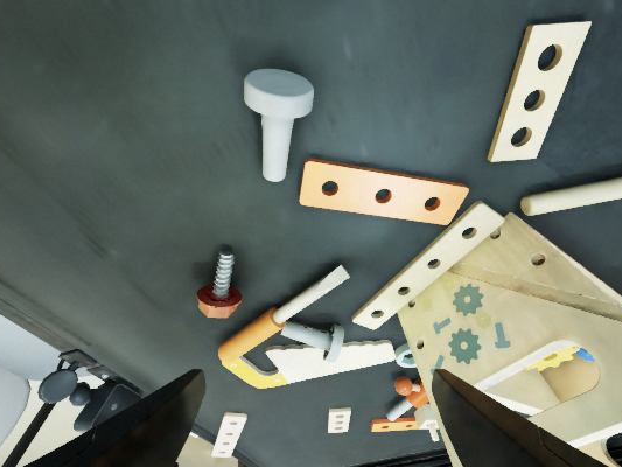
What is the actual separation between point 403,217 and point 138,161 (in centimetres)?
17.3

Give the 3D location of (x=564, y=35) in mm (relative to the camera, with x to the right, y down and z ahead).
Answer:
(127, -99, 137)

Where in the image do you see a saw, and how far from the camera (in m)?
(309, 364), 0.308 m

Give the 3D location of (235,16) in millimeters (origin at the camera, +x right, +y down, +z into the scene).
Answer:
(-35, -102, 135)

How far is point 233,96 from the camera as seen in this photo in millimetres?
155

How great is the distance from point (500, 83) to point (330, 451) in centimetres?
56.7

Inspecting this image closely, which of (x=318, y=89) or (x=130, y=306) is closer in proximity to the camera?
(x=318, y=89)

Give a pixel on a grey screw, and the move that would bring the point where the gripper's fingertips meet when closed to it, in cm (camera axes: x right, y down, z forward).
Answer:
(282,91), offset (-1.6, -11.8, 2.0)

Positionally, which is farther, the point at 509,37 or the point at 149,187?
the point at 149,187

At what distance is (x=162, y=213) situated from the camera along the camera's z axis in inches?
7.76

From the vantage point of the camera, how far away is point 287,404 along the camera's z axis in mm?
374

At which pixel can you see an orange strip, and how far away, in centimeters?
(400, 202), 19.0 centimeters

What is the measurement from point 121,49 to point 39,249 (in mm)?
160

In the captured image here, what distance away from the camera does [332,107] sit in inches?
6.29

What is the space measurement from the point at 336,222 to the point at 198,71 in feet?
0.398

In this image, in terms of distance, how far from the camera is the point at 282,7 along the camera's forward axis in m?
0.133

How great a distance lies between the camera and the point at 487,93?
157mm

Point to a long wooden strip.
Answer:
[411,277]

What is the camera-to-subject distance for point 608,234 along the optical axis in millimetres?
221

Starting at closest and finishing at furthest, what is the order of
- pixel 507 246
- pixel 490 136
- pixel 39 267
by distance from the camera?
pixel 490 136, pixel 507 246, pixel 39 267

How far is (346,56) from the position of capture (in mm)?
145

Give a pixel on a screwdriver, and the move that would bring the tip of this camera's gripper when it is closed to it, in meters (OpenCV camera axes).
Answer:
[249,340], offset (-0.057, 0.040, 0.146)
